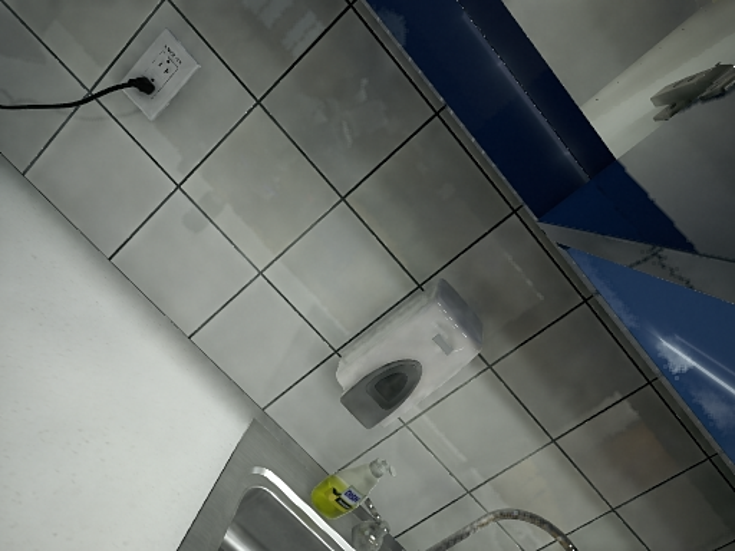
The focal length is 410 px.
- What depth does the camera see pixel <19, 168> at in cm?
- 71.7cm
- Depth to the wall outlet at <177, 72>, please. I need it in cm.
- 64.7cm
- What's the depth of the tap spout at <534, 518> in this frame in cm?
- 70.9cm
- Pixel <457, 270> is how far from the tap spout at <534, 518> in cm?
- 45.2cm
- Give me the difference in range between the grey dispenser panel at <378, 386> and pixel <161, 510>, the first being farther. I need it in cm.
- 11.8cm
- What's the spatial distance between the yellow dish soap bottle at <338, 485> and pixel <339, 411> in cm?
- 13.1cm
